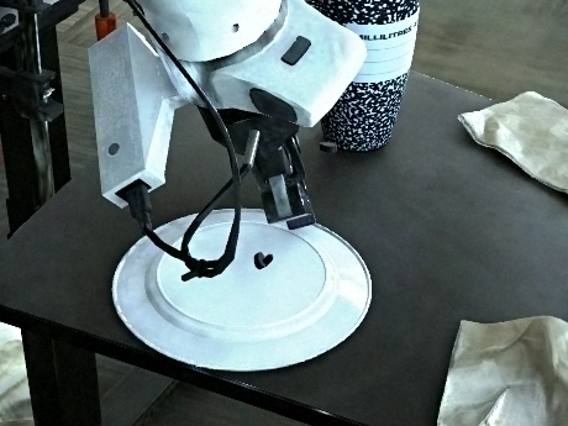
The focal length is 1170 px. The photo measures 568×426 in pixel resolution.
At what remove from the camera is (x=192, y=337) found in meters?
0.80

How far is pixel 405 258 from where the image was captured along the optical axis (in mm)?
897

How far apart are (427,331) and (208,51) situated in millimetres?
266

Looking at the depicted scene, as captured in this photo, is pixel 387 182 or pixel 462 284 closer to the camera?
pixel 462 284

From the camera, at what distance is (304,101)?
696mm

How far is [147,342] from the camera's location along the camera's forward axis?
2.632 feet

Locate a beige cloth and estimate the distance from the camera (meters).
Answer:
(509, 424), 0.746 meters

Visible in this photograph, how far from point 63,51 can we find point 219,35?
6.814 feet

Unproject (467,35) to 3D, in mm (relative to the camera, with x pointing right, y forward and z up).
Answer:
(431, 2801, 418)

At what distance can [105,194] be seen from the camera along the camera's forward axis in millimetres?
732

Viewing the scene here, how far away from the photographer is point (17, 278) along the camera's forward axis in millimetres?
864

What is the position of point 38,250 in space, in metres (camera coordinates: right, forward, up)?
(-0.189, 0.894, -0.028)

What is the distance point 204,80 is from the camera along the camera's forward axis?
0.72 metres

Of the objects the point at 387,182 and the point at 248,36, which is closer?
the point at 248,36

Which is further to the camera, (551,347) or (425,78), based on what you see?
(425,78)

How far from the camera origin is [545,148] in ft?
3.37

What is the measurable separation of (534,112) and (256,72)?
0.44 metres

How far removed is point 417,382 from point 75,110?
1.80 metres
